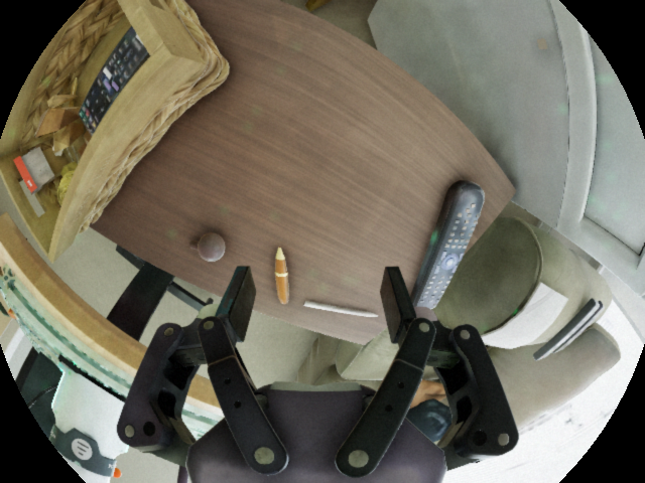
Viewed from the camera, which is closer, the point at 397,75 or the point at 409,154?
the point at 397,75

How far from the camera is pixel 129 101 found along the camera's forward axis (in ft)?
0.28

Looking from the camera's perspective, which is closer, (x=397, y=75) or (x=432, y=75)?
(x=397, y=75)

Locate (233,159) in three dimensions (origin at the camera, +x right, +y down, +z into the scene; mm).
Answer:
(-96, -89, 228)

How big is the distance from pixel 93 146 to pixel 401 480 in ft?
0.75

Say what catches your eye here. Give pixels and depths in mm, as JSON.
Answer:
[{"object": "large black remote control", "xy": [456, 229], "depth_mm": 259}, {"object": "sphere-shaped toy", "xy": [213, 252], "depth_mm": 255}, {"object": "wooden pen", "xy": [282, 286], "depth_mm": 314}, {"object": "white pen", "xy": [369, 315], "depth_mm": 365}]

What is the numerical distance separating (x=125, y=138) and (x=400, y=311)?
0.22 meters

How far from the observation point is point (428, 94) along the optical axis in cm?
19.3

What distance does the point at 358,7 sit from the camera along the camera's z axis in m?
0.48

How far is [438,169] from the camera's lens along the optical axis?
0.790 ft

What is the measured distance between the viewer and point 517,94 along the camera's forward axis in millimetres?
176

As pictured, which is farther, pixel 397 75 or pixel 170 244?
pixel 170 244

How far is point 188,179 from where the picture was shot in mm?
236

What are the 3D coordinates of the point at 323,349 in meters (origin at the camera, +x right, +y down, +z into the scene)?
(0.003, 0.565, 1.127)

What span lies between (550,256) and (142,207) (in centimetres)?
56.7

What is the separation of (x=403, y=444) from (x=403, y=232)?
263mm

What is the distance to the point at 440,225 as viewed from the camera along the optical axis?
264 millimetres

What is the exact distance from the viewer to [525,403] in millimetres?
516
